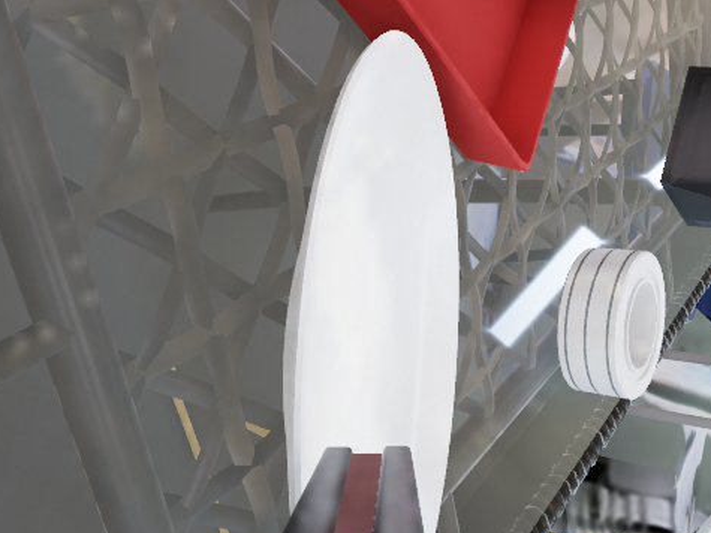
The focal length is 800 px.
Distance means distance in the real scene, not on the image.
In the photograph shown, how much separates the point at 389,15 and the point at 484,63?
0.074 metres

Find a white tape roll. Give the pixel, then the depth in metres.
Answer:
(597, 316), 0.337 metres

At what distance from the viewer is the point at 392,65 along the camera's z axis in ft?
0.617

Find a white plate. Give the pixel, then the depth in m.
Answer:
(371, 153), 0.202 m

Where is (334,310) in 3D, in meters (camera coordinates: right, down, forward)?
(-0.005, 0.010, 0.183)

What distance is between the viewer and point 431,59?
0.223 metres

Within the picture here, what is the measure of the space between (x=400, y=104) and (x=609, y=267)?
17.5 cm

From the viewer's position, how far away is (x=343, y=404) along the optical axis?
19.2 cm

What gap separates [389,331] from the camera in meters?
0.233

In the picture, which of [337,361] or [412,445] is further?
[412,445]

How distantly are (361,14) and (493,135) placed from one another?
0.059 metres

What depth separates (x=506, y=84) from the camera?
0.284 m

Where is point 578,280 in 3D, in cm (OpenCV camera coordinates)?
(9.8, 0.6, 34.8)

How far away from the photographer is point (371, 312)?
0.214 meters

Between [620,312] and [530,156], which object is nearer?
[530,156]

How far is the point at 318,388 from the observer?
17.4cm

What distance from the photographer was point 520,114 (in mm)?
276

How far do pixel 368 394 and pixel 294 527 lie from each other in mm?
117

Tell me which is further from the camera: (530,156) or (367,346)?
(530,156)
